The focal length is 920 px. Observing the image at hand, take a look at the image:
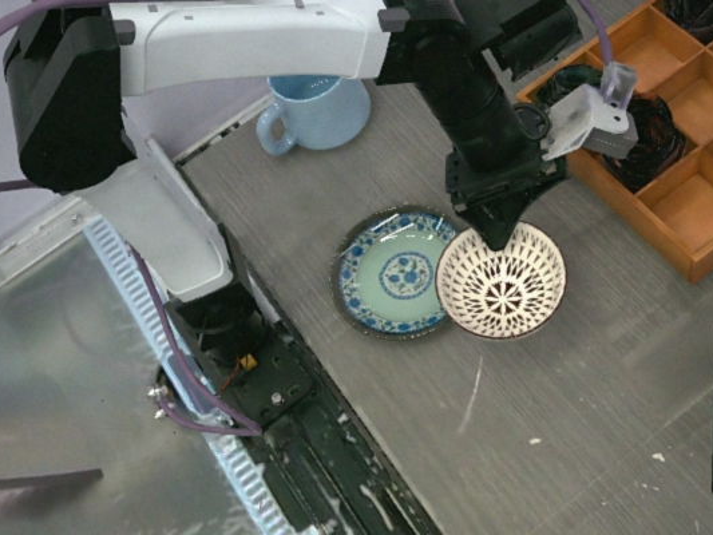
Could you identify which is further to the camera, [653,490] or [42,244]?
[42,244]

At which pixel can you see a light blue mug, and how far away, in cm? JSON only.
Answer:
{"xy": [323, 100], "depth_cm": 98.2}

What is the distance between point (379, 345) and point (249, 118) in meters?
0.358

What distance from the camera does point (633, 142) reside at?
0.712 meters

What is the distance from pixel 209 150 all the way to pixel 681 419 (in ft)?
1.990

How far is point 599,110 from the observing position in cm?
71.3

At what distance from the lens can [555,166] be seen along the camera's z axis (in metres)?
0.737

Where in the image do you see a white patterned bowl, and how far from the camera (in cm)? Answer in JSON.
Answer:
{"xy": [513, 278], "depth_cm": 84.5}

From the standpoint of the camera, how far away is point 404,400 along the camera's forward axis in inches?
35.02

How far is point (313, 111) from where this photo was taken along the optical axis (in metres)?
0.992

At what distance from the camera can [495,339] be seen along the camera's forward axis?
2.550 feet

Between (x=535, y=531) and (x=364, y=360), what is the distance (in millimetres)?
234

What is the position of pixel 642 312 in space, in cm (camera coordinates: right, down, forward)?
(27.2, 4.3, 87.0)

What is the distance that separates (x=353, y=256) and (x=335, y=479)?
23.2cm

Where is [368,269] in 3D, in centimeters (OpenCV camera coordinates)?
(1.3, 0.2, 96.1)

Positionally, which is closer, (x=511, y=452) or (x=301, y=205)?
(x=511, y=452)

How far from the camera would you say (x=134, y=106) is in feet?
3.556

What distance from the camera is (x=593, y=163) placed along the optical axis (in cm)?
90.0

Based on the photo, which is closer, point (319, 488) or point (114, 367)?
point (319, 488)
